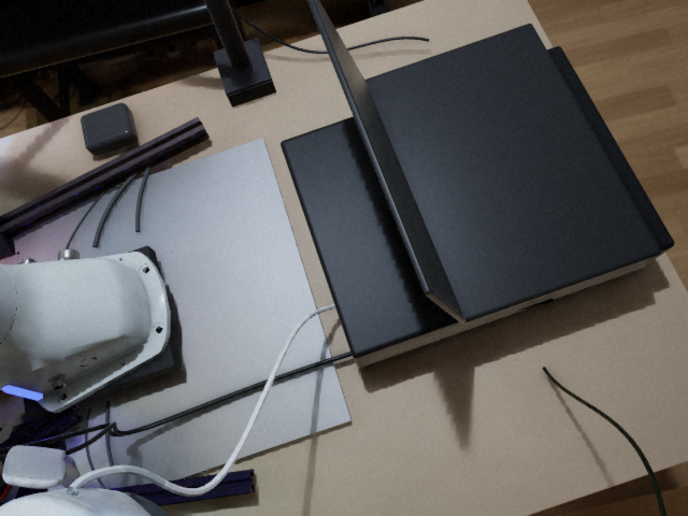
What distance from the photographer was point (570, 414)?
2.119 feet

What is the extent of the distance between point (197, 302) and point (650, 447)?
57.3cm

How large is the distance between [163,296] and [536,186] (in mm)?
460

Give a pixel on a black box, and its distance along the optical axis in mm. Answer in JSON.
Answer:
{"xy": [457, 175], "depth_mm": 638}

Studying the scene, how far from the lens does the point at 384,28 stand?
84.2 centimetres

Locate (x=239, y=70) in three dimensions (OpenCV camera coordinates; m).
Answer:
(-0.153, -0.275, 0.804)

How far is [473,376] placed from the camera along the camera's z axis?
66.9cm

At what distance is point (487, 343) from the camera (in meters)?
0.680

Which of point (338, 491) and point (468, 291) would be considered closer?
point (468, 291)

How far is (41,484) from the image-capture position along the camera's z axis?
0.305 metres

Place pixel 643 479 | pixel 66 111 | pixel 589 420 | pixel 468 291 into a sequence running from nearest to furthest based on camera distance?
pixel 468 291 → pixel 589 420 → pixel 643 479 → pixel 66 111

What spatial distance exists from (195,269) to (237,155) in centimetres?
17.5

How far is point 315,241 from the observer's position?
0.646 metres

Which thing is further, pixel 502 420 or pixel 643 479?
pixel 643 479

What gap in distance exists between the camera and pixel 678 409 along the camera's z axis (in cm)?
63.7

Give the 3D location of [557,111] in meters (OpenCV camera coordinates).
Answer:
(0.253, -0.174, 0.652)

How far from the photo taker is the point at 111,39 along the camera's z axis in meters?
1.268

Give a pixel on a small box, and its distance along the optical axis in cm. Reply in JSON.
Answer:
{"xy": [98, 135], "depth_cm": 79.0}

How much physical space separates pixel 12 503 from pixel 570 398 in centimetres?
57.4
